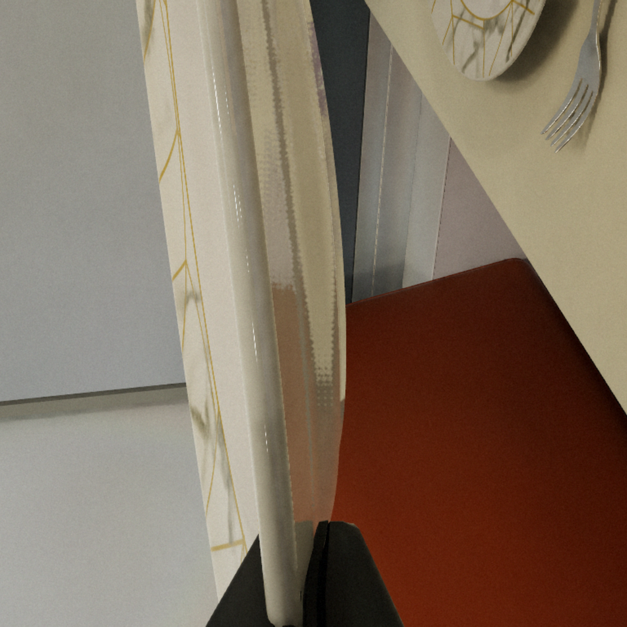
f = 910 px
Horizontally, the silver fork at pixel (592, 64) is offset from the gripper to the right.
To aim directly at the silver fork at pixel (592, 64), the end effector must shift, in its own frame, down.
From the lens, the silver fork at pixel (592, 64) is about 469 mm away.
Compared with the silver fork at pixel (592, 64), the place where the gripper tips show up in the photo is lower.
